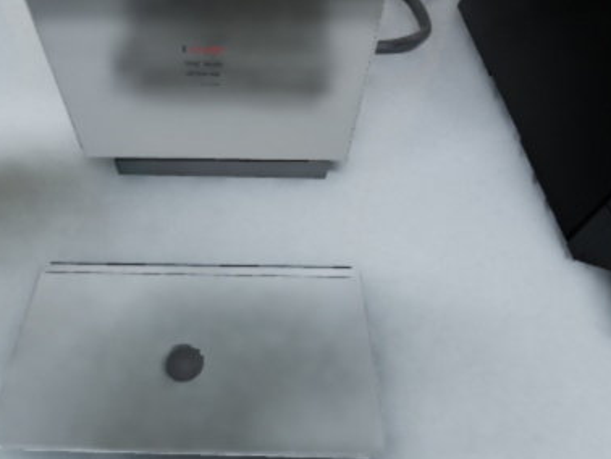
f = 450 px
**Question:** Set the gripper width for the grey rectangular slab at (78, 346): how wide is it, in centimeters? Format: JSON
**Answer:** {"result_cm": 9.0}

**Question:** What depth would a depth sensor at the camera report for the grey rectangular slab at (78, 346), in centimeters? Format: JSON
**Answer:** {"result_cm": 22.2}

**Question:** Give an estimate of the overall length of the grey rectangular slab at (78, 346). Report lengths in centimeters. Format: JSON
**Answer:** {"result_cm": 17.4}

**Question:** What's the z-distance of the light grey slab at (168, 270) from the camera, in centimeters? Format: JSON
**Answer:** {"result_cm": 24.6}

